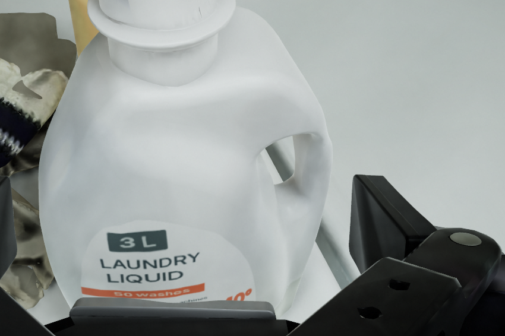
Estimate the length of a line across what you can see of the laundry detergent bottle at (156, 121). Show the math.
Real size ≈ 15.0 cm
Endpoints: (52, 117), (327, 130)
Size in the image = √((327 − 52)² + (130 − 117)²) = 275 px
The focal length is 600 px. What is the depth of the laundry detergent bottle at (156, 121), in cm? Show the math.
Distance from the camera = focal length × real size / size in the image = 600 × 15.0 / 275 = 32.7 cm
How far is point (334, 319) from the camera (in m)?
0.07
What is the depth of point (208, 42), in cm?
27.4
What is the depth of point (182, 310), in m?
0.09
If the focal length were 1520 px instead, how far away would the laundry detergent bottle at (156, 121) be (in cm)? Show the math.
Distance from the camera = focal length × real size / size in the image = 1520 × 15.0 / 275 = 82.9 cm
